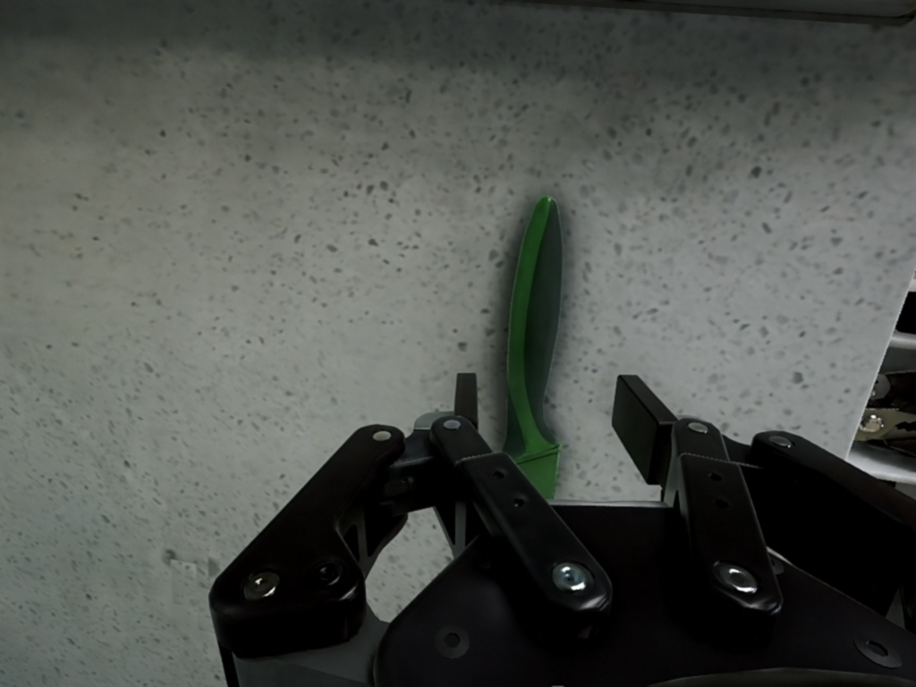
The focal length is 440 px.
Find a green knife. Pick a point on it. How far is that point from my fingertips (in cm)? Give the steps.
Where the fingertips would meet: at (542, 394), depth: about 16.9 cm
Green knife: at (528, 334), depth: about 18.6 cm
Ahead = object depth - fingertip depth = 18.6 - 16.9 = 1.7 cm
Right of the fingertips: about -0.3 cm
Down from the fingertips: about -2.4 cm
Total distance = sqrt(ahead^2 + right^2 + down^2) = sqrt(1.7^2 + (-0.3)^2 + (-2.4)^2) = 3.0 cm
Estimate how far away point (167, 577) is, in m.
0.264
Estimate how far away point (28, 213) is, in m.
0.220
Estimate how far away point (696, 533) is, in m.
0.076
